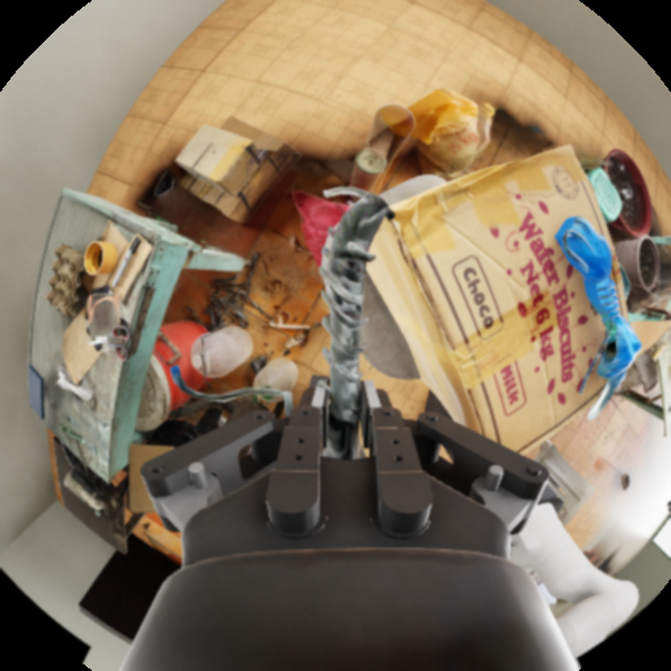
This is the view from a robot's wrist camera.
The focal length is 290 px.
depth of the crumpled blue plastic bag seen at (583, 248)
roughly 0.202 metres
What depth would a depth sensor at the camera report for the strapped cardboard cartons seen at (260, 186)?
roughly 1.041 metres
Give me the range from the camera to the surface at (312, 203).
roughly 0.983 metres
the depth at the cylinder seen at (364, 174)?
roughly 0.815 metres
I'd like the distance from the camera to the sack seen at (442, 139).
roughly 0.805 metres
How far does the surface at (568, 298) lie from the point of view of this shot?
roughly 0.233 metres
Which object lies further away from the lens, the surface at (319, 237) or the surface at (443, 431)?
the surface at (319, 237)
